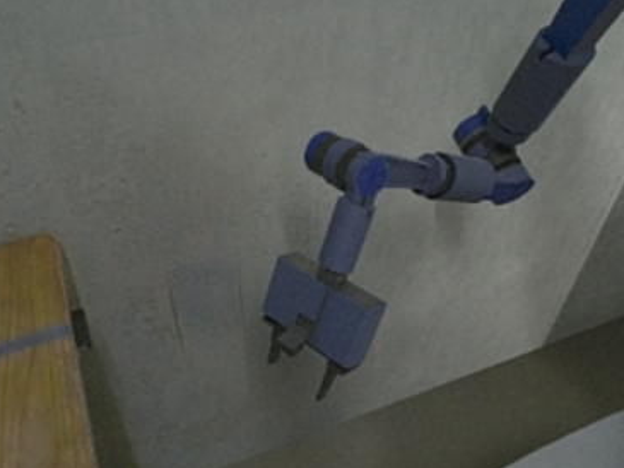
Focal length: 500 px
Question: Need the farther of pixel (575, 198) and pixel (500, 82) from the camera.
Answer: Pixel (575, 198), by depth.

Question: What margin of depth does pixel (226, 313) have over pixel (16, 448)? Measure in cm. Round it.
Answer: 54 cm behind.

Question: what is distance between pixel (332, 198) and pixel (575, 198)
Measure in cm. Round it.
Answer: ~69 cm

Question: Depth reading at pixel (332, 198)? Measure in cm. Round it.
Answer: Approximately 96 cm.

Question: Estimate how far pixel (226, 313) lies from pixel (16, 448) in the physical scene. Measure in cm. Round it.
Answer: 56 cm or so.

Question: Do you think pixel (477, 241) or pixel (17, 455) is closer to the camera?
Answer: It's pixel (17, 455).

